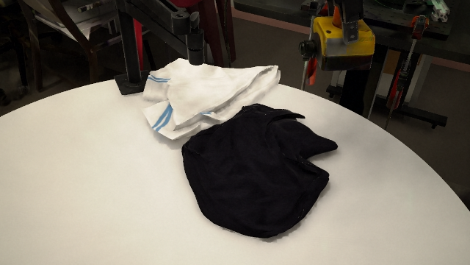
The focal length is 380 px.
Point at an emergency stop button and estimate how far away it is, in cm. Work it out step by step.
Location: (328, 27)
Endpoints: (313, 26), (371, 64)
Size in the image = √((371 − 313)² + (64 − 26)²) = 69 px
Real size ≈ 10.8 cm
Depth = focal length × real size / size in the image = 380 × 10.8 / 69 = 59.5 cm
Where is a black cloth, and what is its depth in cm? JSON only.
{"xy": [231, 173], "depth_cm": 60.8}
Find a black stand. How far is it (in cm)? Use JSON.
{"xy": [158, 19], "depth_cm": 62.6}
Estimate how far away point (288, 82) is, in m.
2.230
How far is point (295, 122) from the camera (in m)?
0.715
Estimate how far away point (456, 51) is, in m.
0.706
